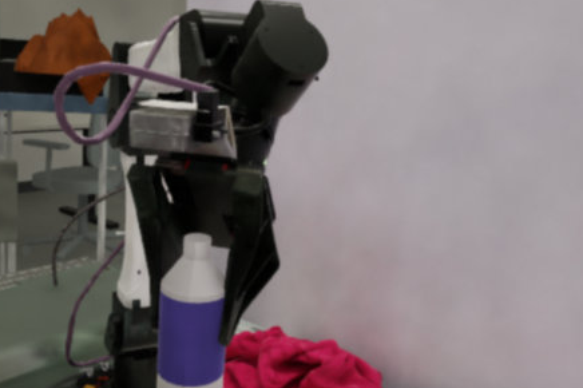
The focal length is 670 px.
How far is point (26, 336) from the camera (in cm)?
106.8
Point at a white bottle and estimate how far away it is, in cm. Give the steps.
Position in the image: (197, 361)
Edge pixels: (159, 329), (219, 332)
Size in the image = sqrt((219 - 159)^2 + (332 - 329)^2) = 60 px
True size: about 4.3 cm
Distance from the camera = focal length * true size / size in the image = 670 * 4.3 / 60 = 48.0 cm
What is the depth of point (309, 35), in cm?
50.0
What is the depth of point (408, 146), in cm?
94.9
